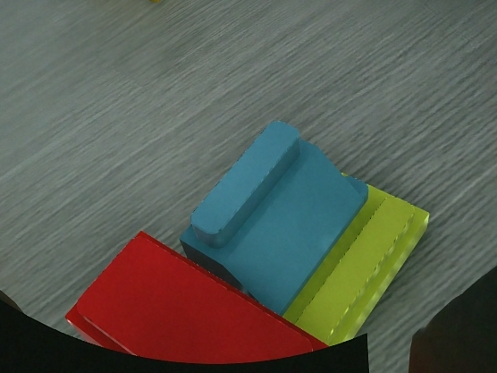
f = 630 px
Input: Distance from the end of the fingers to point 233,126, please.
Output: 5.9 inches
Input: Are the gripper fingertips closer than 6 inches to point 305,320?
Output: yep
Input: How far apart are the jaw tips and point 464,41?
Output: 7.6 inches
